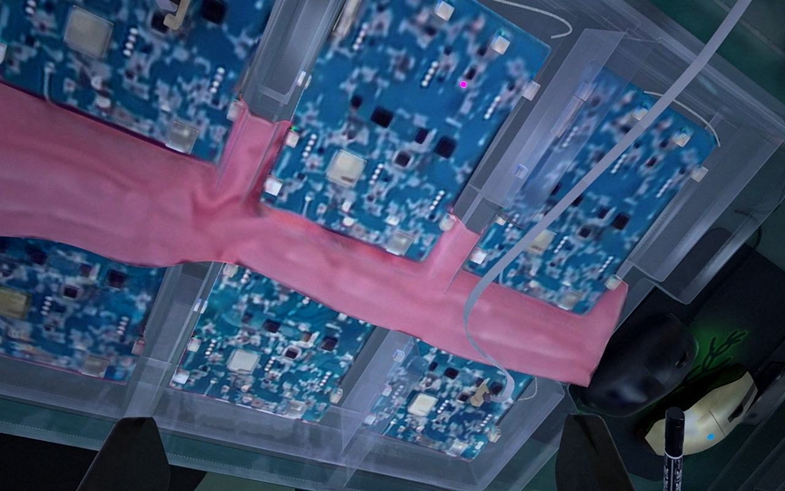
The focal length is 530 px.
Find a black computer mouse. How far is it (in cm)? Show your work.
Pixel: (643, 355)
Edge pixels: (594, 410), (687, 329)
Size in pixels = sqrt((687 - 594)^2 + (410 - 329)^2) = 123 px
Actual size ≈ 10.6 cm
Distance = focal length * actual size / size in pixels = 530 * 10.6 / 123 = 45.7 cm
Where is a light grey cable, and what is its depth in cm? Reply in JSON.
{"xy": [699, 61], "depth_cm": 25.3}
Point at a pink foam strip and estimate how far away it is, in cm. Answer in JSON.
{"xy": [103, 183], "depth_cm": 26.6}
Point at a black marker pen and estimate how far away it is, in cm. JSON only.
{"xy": [671, 466], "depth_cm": 32.6}
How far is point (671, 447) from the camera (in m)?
0.315
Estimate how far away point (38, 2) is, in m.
0.233
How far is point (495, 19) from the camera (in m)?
0.269
